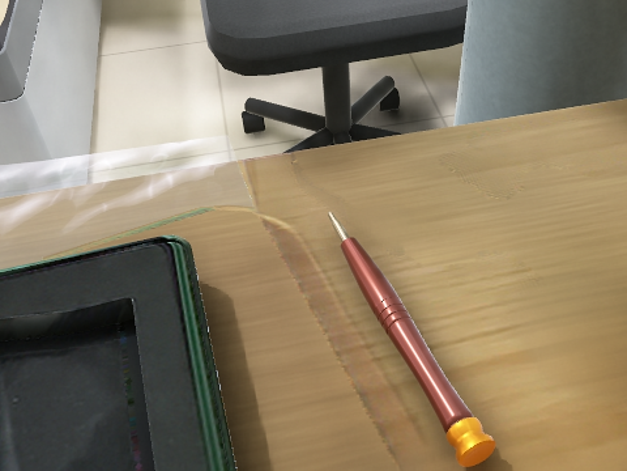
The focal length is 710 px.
Q1. What's the z-distance of the spot at column 323, row 403 from the camera? (Unit: inches) Tell me briefly.
A1. Estimated at 8.5 inches.

Q2. How far apart are the red precision screwdriver located at column 469, row 438 and the spot at column 63, row 454 in real space, point to point? (Unit: inches) Tell me briefly.
A2. Around 4.5 inches, point to point.

Q3. closer one? the spot at column 302, row 304 / the red precision screwdriver located at column 469, row 438
Answer in a sentence.
A3. The closer one is the red precision screwdriver located at column 469, row 438.

Q4. Which has the lower depth value, the spot at column 281, row 366 or the spot at column 376, row 145? Answer in a sentence.
A4. Pretty sure it's the spot at column 281, row 366.

Q5. Does the spot at column 244, row 304 lie farther from the camera than the spot at column 63, row 454?
A5. Yes.

Q6. Can you measure the spot at column 302, row 304 to the spot at column 323, row 403? (Unit: inches) Tell me briefly.
A6. About 1.6 inches.

Q7. how far is it the spot at column 5, row 410 to the spot at column 376, row 145
(Unit: inches) Answer in a sentence.
A7. It comes to 6.8 inches.

Q8. Can you measure the spot at column 244, row 304 to the spot at column 281, row 366? (Unit: inches) Tell me briefly.
A8. Best guess: 1.2 inches.

